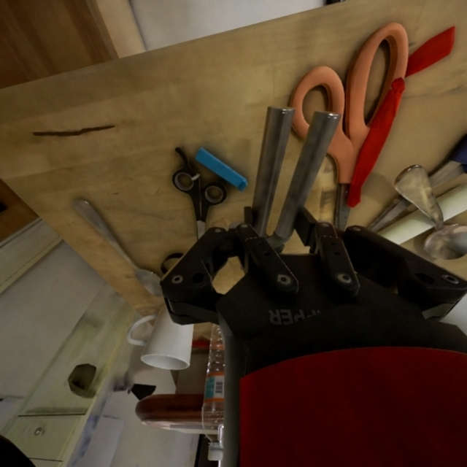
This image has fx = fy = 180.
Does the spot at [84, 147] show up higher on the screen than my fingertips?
Yes
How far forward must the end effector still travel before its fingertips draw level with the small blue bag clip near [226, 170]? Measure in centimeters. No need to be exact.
About 3 cm
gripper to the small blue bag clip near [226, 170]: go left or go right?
Left
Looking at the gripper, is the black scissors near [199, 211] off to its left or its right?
Left
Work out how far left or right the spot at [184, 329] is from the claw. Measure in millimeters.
Left: 125 mm
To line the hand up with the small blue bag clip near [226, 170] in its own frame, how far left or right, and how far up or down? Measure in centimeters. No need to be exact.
Left: 4 cm, up: 3 cm
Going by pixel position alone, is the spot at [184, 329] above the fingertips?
No
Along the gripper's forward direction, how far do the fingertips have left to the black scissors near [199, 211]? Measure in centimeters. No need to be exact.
About 4 cm
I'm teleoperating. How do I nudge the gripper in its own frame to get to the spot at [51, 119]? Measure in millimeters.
Left: 208 mm, up: 78 mm, forward: 36 mm
